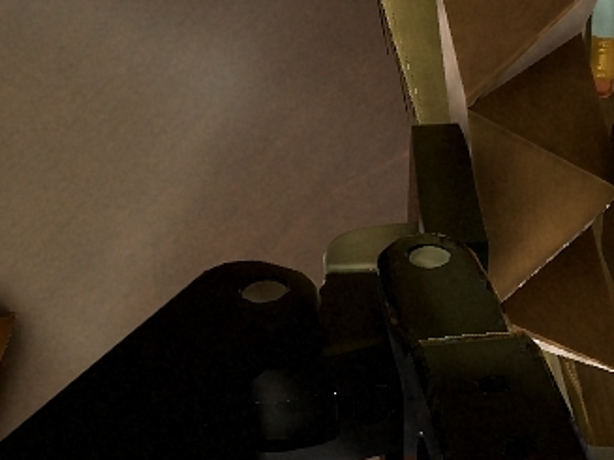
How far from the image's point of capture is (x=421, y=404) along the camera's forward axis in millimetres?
104

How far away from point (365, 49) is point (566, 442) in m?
0.23

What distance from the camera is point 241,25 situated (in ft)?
1.02

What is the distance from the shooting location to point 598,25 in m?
0.29

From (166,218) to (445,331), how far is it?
0.747 feet

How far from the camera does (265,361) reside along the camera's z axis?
11.9 cm

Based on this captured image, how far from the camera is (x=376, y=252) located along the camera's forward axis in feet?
0.47

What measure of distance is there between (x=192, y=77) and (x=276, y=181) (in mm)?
36

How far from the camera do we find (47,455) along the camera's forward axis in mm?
103

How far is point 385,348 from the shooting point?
0.13 meters

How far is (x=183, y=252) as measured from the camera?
34.2cm

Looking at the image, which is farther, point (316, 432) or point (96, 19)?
point (96, 19)

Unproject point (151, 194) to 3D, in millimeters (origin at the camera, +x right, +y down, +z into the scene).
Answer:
(-42, -10, 334)

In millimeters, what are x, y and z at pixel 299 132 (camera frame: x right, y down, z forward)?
(-2, -26, 324)

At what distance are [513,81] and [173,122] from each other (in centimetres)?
17.4

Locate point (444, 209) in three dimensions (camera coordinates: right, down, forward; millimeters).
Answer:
(17, -3, 147)

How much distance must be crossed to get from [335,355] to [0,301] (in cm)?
24.5

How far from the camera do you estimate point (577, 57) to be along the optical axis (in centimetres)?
17.1
